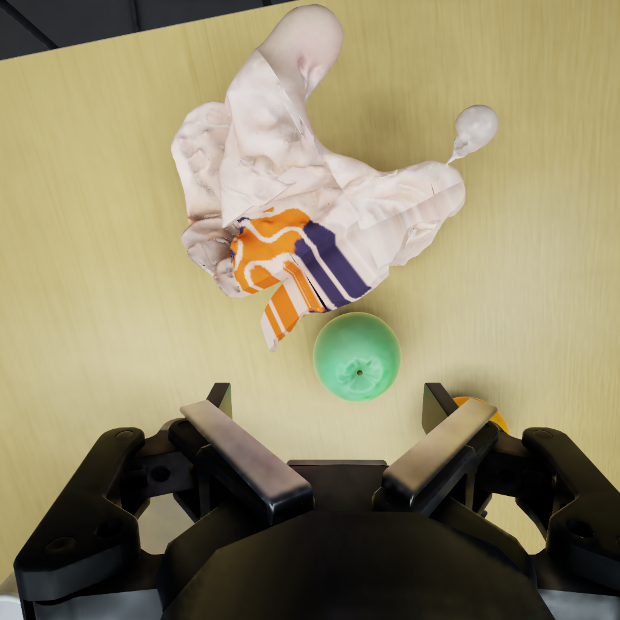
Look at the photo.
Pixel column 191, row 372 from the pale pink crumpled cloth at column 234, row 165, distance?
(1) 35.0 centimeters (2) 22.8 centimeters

(2)

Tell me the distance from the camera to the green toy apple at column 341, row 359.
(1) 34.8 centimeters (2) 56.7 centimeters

(1)

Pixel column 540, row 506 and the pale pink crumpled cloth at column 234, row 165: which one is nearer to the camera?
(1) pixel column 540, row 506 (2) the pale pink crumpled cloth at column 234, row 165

(1)

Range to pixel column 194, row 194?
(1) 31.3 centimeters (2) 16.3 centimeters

(1)

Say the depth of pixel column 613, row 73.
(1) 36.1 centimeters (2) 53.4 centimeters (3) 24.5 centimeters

(1)

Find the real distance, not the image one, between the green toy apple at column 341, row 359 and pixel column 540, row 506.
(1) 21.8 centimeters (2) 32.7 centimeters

(1)

